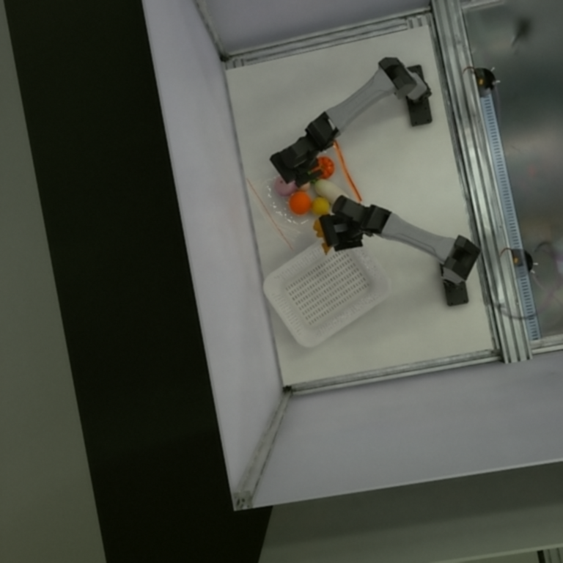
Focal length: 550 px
Give me the depth of point (466, 60). Reply in plain English.

About 184 centimeters.

Less than 300 centimeters between the lens and the clear zip top bag seen at (263, 193)? Reply YES or NO.

YES.

Need depth of point (438, 140) from the camera. Reply in plain English.

Roughly 184 centimeters.

Give me the depth of the orange round fruit seen at (300, 207). Reply in plain English.

Depth: 180 centimeters.

Quick one: depth of point (428, 526)? Reply in plain English.

The depth is 105 centimeters.

Need the closer of point (154, 330) and point (499, 18) to the camera. Reply in plain English.

Point (499, 18), I think.

How far away from the viewer does the white plastic basket seen at (375, 287) sit? Reply in plain English.

About 182 centimeters.

